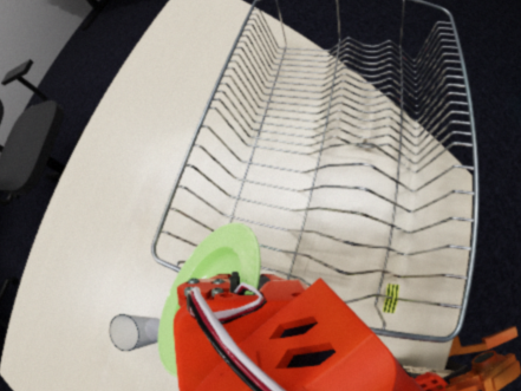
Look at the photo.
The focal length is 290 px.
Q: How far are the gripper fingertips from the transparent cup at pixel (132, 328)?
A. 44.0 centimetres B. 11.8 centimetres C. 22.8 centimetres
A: C
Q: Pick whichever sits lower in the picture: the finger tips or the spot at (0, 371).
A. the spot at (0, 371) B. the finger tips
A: A
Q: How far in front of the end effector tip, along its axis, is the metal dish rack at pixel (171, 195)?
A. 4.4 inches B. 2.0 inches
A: A
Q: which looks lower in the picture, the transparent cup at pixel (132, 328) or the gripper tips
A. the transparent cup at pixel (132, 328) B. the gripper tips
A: A
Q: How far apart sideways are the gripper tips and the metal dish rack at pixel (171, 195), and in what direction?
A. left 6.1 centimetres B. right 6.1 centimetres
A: A
